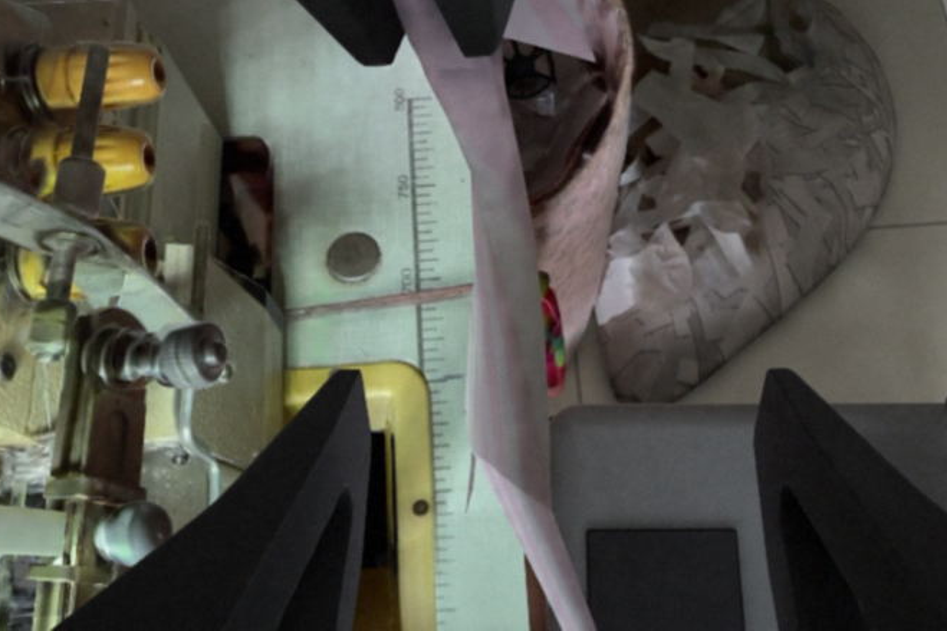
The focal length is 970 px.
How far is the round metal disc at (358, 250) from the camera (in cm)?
45.6
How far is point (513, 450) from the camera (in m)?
0.133
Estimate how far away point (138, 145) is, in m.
0.278
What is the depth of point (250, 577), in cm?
8.1
